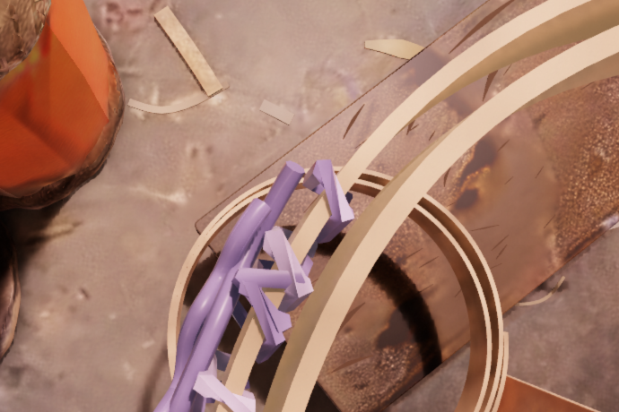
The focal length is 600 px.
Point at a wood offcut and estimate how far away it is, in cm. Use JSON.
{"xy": [182, 41], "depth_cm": 49.9}
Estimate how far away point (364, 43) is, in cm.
50.7
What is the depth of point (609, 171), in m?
0.402
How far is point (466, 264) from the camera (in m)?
0.319
